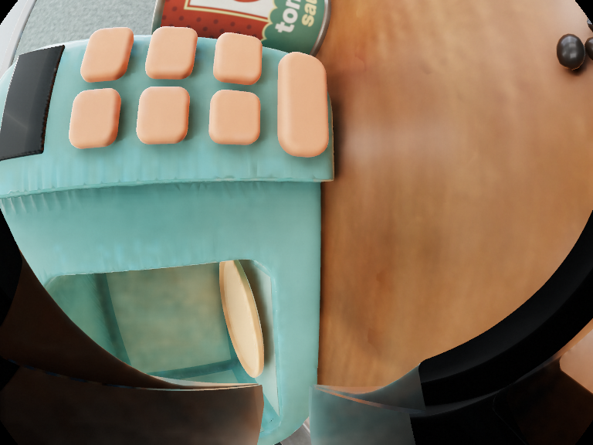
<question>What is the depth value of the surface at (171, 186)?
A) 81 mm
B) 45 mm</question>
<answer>A</answer>
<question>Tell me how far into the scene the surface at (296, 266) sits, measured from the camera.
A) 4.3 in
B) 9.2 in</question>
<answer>A</answer>
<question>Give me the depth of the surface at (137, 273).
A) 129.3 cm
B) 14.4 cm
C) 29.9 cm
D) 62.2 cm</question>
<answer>B</answer>
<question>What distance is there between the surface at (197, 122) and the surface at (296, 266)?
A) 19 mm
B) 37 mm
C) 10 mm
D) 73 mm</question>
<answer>D</answer>
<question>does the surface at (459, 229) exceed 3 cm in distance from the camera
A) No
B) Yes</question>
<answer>B</answer>
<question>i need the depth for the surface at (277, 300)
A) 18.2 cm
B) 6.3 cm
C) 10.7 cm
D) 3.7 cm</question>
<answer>C</answer>
